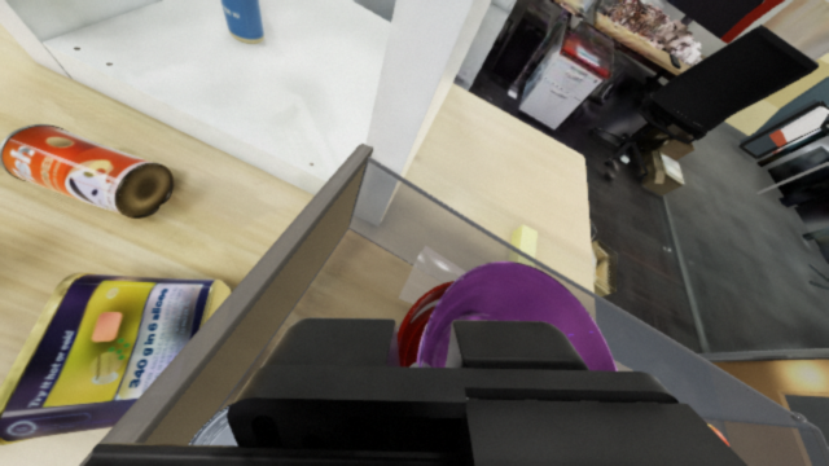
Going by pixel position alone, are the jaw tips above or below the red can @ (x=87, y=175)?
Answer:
below
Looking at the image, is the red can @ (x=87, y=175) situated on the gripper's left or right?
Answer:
left
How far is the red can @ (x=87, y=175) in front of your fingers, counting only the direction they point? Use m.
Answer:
0.096
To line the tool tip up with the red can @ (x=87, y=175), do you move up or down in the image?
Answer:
up
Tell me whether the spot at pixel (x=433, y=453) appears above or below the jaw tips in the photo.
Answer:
below
